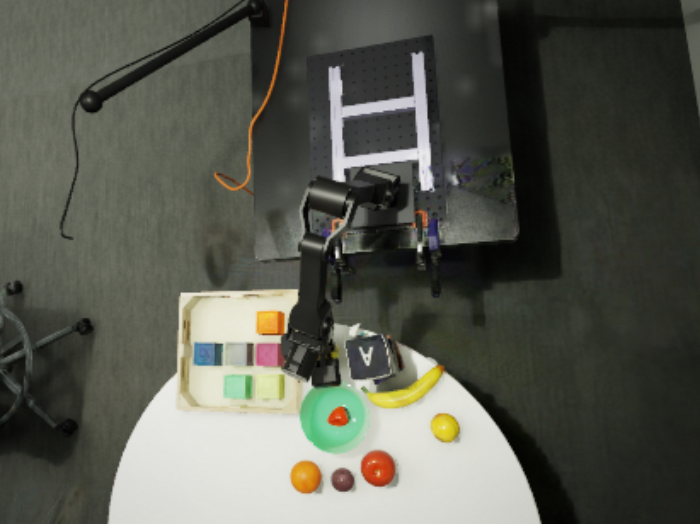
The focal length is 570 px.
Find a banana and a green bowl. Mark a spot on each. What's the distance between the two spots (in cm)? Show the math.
Banana: pixel (402, 398), depth ≈ 122.6 cm
Green bowl: pixel (353, 400), depth ≈ 128.3 cm
Gap in the image plane ≈ 10.1 cm
Depth gap = 128.3 - 122.6 = 5.7 cm
Straight-line distance = √(gap in the image plane² + depth gap²) = √(10.1² + 5.7²) = 11.6 cm
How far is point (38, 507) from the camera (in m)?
2.331
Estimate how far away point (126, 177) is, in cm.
244.0
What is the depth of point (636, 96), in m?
1.912
